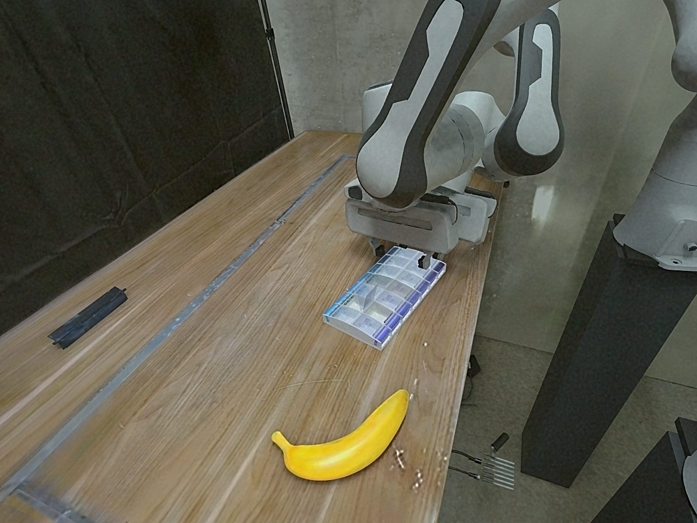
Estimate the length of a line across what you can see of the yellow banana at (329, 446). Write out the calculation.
True size ~ 13.8 cm
Edges: (284, 462), (401, 423)
Size in pixels = sqrt((401 - 284)**2 + (462 - 423)**2) = 123 px
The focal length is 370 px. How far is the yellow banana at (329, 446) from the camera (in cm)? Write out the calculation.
Distance from the camera = focal length * true size / size in pixels = 370 * 13.8 / 123 = 41.5 cm
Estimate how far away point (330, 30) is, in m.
1.21
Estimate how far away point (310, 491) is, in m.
0.41
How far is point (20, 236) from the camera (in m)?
0.63
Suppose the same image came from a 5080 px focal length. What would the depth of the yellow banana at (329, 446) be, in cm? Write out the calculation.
Distance from the camera = focal length * true size / size in pixels = 5080 * 13.8 / 123 = 570.0 cm
